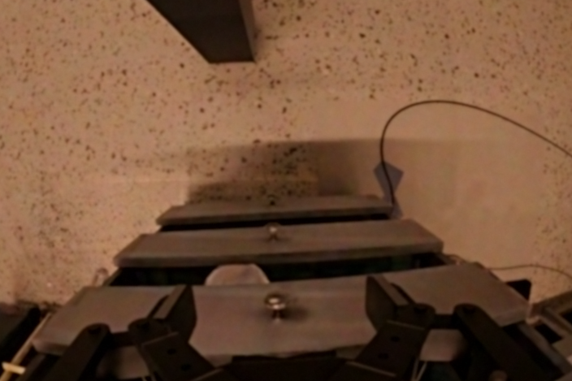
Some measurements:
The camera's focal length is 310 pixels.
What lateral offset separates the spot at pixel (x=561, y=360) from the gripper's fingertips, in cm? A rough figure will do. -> Right by 28 cm
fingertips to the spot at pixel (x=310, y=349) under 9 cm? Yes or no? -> No
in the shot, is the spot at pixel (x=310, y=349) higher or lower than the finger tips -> Lower
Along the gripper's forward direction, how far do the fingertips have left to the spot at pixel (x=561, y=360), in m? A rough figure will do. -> 0.01 m
